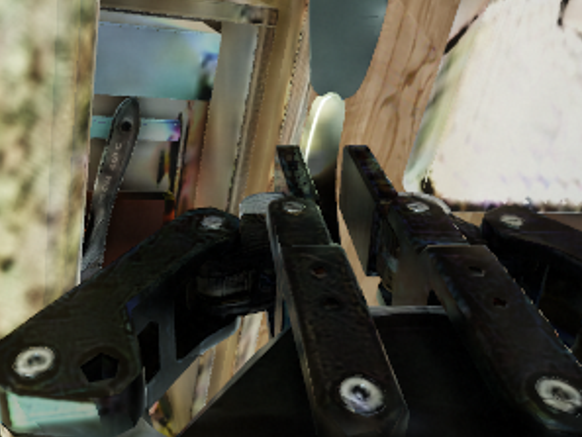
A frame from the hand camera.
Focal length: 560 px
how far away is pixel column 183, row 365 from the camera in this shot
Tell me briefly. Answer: Looks like 11.5 cm.
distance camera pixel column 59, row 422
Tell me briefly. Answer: Estimated at 7.8 cm.
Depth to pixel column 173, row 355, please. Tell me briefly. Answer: Around 11.1 cm.
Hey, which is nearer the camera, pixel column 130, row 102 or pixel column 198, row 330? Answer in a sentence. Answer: Pixel column 198, row 330 is closer to the camera.
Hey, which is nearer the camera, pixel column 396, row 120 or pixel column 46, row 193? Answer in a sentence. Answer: Pixel column 46, row 193 is nearer the lens.
